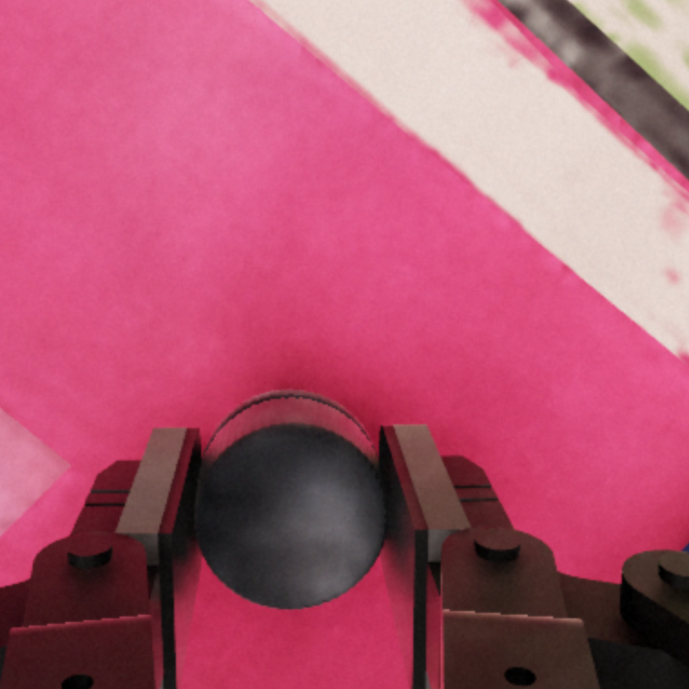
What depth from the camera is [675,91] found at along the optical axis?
16.1cm

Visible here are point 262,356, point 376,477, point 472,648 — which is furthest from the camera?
point 262,356

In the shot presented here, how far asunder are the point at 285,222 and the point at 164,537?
0.200 ft

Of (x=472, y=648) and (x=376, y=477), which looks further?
(x=376, y=477)

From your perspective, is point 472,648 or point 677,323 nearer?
point 472,648

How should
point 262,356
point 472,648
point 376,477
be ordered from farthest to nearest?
point 262,356
point 376,477
point 472,648

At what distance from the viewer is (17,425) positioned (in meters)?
0.167

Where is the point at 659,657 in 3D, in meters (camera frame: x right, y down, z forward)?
(0.031, 0.031, 0.106)

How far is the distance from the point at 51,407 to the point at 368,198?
0.205 ft

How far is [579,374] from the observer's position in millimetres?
175

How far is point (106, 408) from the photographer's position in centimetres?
16.8

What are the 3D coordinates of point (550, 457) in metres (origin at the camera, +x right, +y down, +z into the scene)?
(0.035, 0.019, 0.179)

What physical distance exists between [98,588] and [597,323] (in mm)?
100

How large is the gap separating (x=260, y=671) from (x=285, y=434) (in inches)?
2.53

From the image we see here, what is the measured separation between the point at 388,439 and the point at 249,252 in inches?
1.53

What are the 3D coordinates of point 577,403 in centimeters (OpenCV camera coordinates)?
(4.0, 1.0, 17.7)

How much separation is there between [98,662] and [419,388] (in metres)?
0.096

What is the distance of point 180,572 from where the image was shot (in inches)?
5.03

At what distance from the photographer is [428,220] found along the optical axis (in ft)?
0.538

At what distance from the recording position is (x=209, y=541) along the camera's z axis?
0.471 feet

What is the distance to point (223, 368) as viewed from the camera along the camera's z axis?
0.168 meters

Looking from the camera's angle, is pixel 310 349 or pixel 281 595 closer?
pixel 281 595

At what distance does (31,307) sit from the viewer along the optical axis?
6.35 inches
